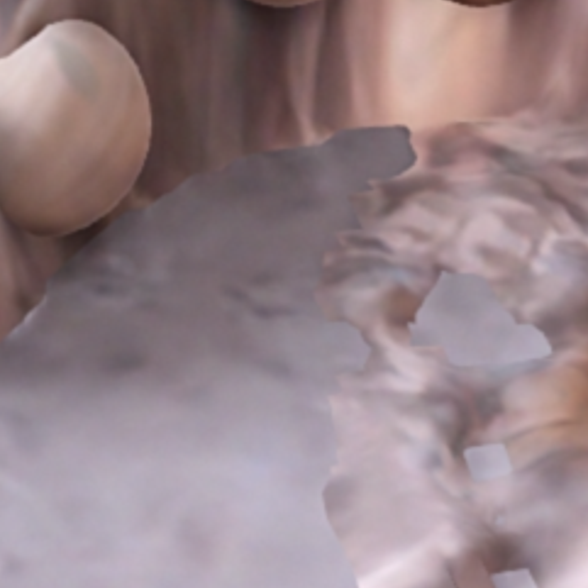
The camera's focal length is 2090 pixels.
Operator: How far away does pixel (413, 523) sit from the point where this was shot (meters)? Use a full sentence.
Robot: Relative to the camera, pixel (413, 523) sits at a depth of 0.533 metres.
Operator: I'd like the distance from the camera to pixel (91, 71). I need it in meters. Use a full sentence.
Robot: Pixel (91, 71) has a depth from the camera of 0.583 metres.
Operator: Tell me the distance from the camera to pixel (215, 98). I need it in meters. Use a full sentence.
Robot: The depth at pixel (215, 98) is 0.653 metres.
